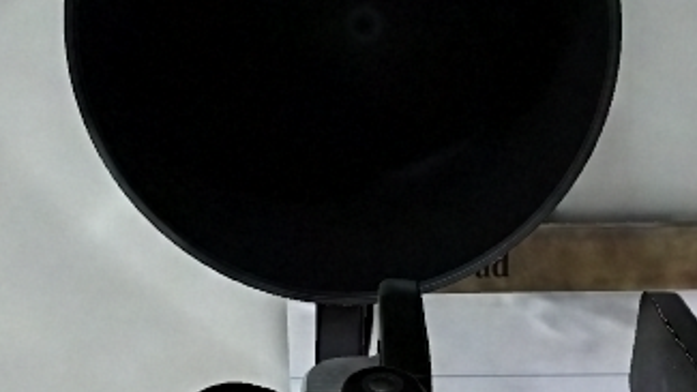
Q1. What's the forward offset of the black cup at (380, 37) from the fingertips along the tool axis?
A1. 13.1 centimeters

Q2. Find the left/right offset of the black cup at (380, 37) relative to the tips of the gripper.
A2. 2.9 centimeters to the left

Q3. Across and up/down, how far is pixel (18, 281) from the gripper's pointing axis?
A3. 15.5 centimeters to the left; 4.8 centimeters down

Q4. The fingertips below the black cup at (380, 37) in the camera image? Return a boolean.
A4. true

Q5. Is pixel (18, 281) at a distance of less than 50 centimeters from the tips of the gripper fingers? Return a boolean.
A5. true

